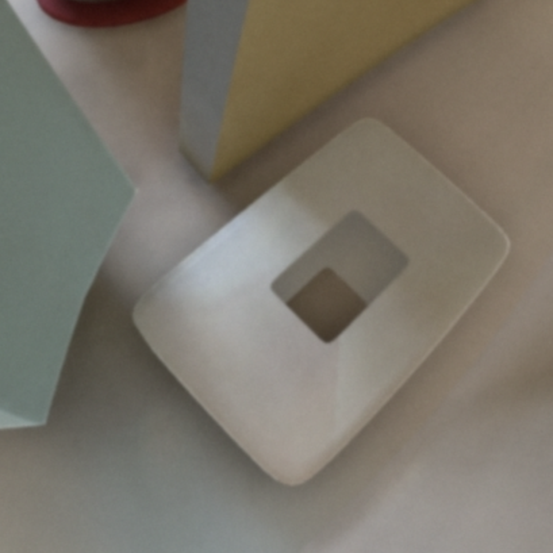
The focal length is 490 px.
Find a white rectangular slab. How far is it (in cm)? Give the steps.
Pixel: (244, 338)
Edges: (244, 211), (409, 376)
Apparent size = √((409 − 244)² + (376 − 211)²) = 233 px
Physical size ≈ 5.2 cm
Distance from the camera = focal length × physical size / apparent size = 490 × 5.2 / 233 = 10.9 cm
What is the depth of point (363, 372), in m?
0.099
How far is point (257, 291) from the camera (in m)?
0.104
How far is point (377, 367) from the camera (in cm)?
9.9
